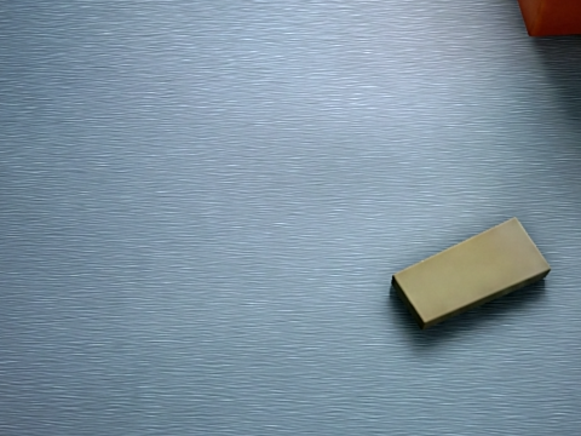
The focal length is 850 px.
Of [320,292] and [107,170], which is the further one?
[107,170]

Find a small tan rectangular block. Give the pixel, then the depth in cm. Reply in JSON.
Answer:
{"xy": [442, 294], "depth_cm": 39.1}

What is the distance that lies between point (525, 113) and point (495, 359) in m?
0.136

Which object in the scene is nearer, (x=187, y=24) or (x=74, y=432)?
(x=74, y=432)

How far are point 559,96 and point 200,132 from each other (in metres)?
0.191

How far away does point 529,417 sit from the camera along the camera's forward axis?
1.240 ft

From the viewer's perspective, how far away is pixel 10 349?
0.396 metres

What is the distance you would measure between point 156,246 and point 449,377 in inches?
6.05

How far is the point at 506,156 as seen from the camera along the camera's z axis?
435 millimetres

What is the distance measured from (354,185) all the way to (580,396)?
0.147 m

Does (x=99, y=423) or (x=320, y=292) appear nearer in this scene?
(x=99, y=423)

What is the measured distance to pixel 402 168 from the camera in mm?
433

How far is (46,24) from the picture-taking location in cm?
47.6

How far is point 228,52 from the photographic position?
0.466m

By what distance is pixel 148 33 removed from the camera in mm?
472

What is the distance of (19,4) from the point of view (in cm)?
48.2

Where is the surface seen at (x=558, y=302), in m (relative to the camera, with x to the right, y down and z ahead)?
(0.127, 0.040, 0.401)

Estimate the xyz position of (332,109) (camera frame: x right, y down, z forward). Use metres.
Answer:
(0.022, -0.057, 0.449)
